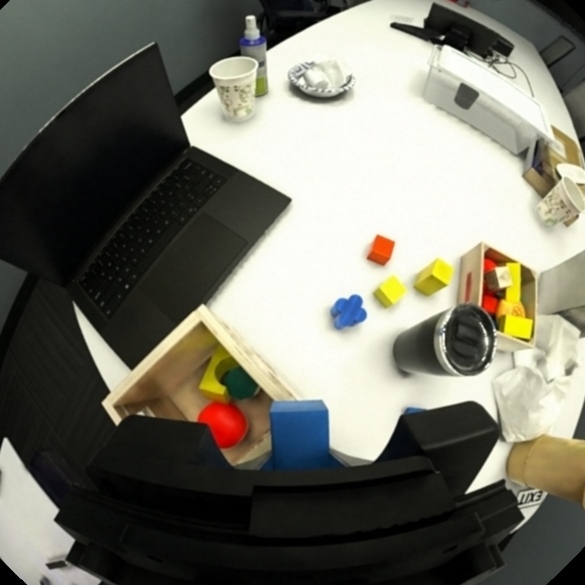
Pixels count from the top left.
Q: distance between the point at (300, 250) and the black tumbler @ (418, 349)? 0.213m.
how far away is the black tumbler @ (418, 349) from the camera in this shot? 0.263m.
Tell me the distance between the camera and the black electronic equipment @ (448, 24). 0.520m.
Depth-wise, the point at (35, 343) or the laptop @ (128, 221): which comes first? The laptop @ (128, 221).
